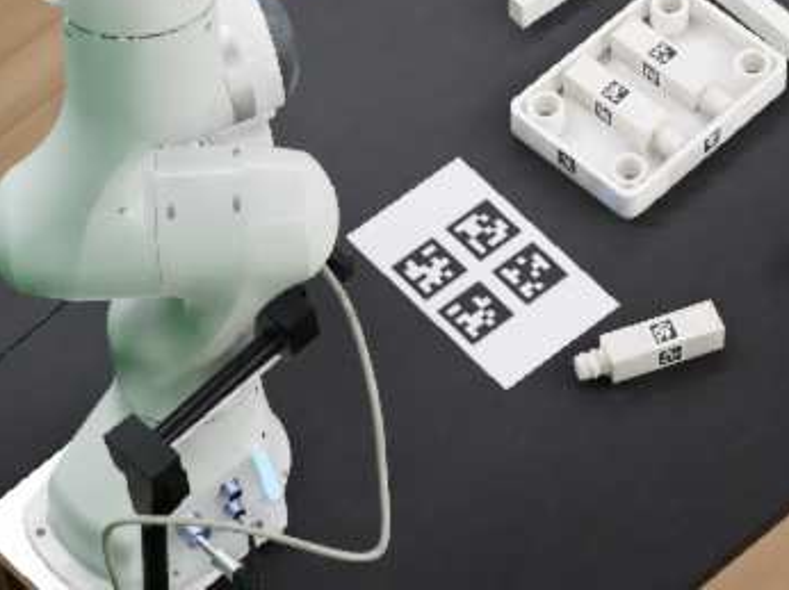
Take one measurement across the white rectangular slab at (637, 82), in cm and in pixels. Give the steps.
Physical size ≈ 15.4 cm
Edges: (595, 33), (703, 159)
Apparent size = sqrt((703 - 595)^2 + (159 - 33)^2) = 166 px
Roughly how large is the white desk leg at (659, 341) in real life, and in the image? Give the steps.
Physical size ≈ 13.0 cm
Edges: (574, 370), (722, 321)
Apparent size = sqrt((722 - 574)^2 + (370 - 321)^2) = 156 px
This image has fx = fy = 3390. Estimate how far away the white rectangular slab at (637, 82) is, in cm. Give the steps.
Depth = focal length * physical size / apparent size = 3390 * 15.4 / 166 = 314.5 cm
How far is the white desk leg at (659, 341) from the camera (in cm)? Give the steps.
Depth = focal length * physical size / apparent size = 3390 * 13.0 / 156 = 282.5 cm
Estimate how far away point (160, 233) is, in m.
2.437
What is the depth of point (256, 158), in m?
2.461
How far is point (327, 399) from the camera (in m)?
2.818
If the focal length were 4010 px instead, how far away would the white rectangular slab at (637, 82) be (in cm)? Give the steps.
Depth = focal length * physical size / apparent size = 4010 * 15.4 / 166 = 372.0 cm
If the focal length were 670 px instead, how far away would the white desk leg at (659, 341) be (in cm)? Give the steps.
Depth = focal length * physical size / apparent size = 670 * 13.0 / 156 = 55.8 cm
